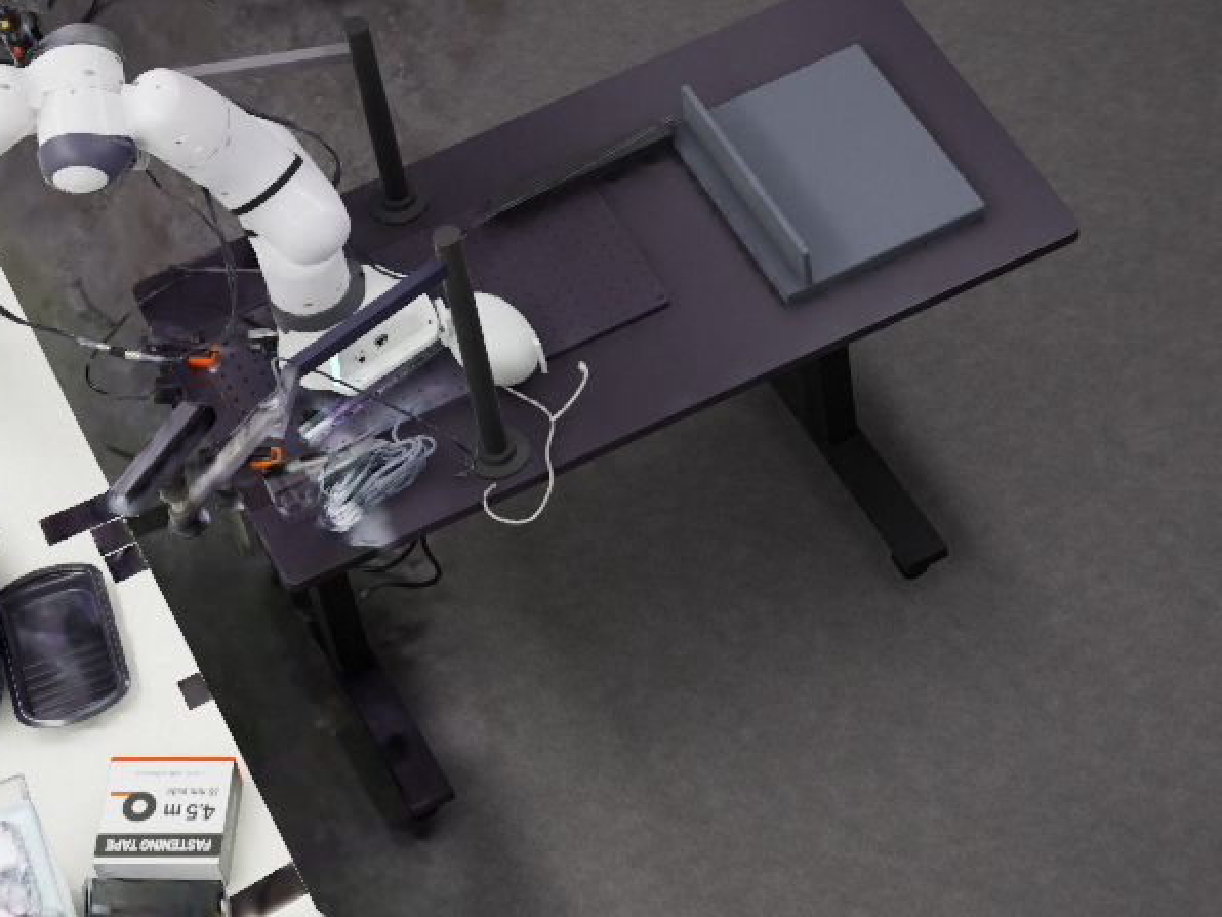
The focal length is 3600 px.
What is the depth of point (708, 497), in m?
5.647
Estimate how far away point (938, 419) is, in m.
5.674
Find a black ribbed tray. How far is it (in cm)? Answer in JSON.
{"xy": [39, 653], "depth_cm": 468.7}
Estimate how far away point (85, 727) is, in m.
4.604
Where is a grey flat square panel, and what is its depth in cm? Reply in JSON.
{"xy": [806, 152], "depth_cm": 507.0}
